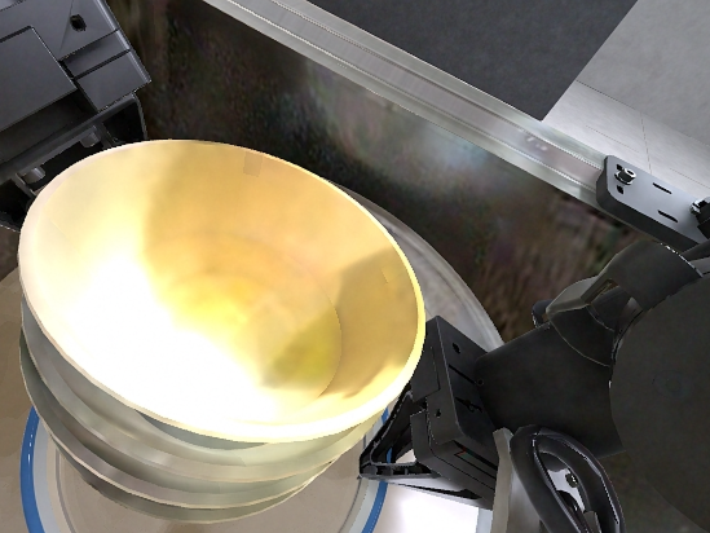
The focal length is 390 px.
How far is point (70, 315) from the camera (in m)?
0.087
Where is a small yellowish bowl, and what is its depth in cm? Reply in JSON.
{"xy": [208, 241], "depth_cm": 16.1}
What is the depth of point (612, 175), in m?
0.287
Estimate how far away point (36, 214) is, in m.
0.095
